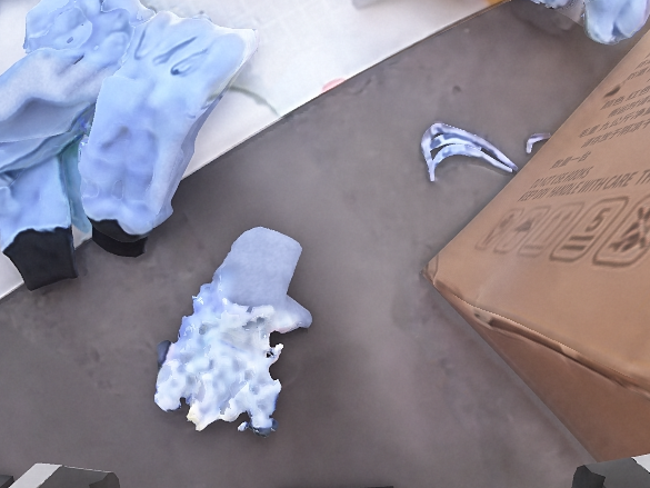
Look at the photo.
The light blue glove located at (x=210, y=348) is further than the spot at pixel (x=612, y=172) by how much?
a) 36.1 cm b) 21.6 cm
b
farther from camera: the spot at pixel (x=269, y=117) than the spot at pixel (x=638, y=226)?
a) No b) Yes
b
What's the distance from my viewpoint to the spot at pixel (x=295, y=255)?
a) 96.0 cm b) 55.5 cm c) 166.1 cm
b
